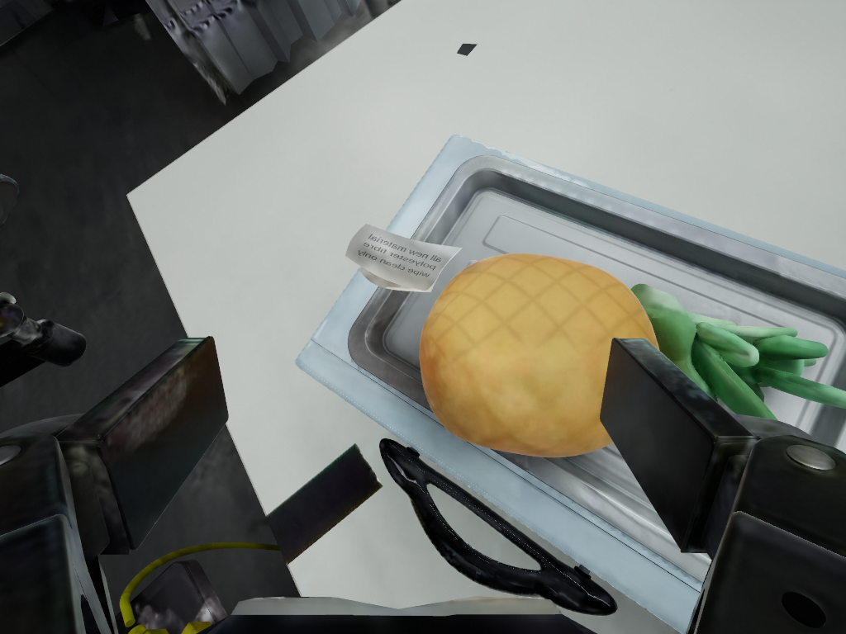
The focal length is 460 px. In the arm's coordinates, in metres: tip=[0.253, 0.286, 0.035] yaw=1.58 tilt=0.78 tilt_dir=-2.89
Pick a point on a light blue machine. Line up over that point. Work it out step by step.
Light blue machine: at (399, 414)
Going straight down, the gripper lands at: (457, 401)
Offset right in the image ≈ -0.041 m
Offset up in the image ≈ 0.006 m (measured parallel to the ground, though from here the point appears below the landing spot)
Image right, in the arm's axes = (cos(yaw), sin(yaw)) = (cos(1.58), sin(1.58)) = (-0.009, 1.000)
Image up, in the arm's axes = (-sin(yaw), cos(yaw)) = (-1.000, -0.009)
Move = offset right * image right + offset up * image up = -0.041 * (-0.009, 1.000) + 0.006 * (-1.000, -0.009) = (-0.006, -0.041) m
Target = tip + move = (0.253, 0.286) + (-0.006, -0.041) = (0.247, 0.245) m
Distance to move = sqrt((-0.006)^2 + (-0.041)^2) = 0.041 m
Lined up already (within 0.02 m)? 0.041 >= 0.02, so no
